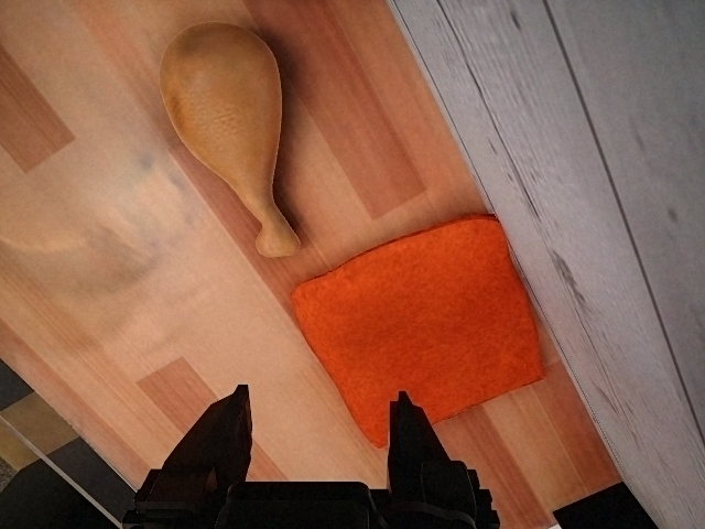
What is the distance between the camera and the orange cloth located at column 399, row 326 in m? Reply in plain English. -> The orange cloth located at column 399, row 326 has a depth from the camera of 0.219 m.
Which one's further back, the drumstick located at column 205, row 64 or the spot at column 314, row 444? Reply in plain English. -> Between the drumstick located at column 205, row 64 and the spot at column 314, row 444, the more distant from the lens is the spot at column 314, row 444.
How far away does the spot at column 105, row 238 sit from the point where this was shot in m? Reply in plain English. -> The depth of the spot at column 105, row 238 is 0.206 m.
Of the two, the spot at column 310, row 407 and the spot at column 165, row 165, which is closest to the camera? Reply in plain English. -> Looking at the spot at column 310, row 407 and the spot at column 165, row 165, the camera sits closer to the spot at column 165, row 165.
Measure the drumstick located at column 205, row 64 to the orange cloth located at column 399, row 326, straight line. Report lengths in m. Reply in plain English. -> Measured in 3D, the distance from the drumstick located at column 205, row 64 to the orange cloth located at column 399, row 326 is 0.140 m.
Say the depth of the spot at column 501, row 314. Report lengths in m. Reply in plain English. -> The estimated depth of the spot at column 501, row 314 from the camera is 0.218 m.
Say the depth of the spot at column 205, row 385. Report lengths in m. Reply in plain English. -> In this image, the depth of the spot at column 205, row 385 is roughly 0.236 m.
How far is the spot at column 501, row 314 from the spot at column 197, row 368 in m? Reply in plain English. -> The spot at column 501, row 314 and the spot at column 197, row 368 sit about 0.157 m from each other.
